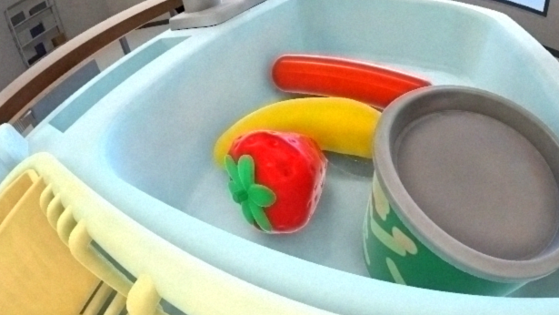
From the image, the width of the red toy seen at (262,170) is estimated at 35 mm.
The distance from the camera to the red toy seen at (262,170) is 80 mm.
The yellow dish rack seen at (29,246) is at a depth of 41 mm.
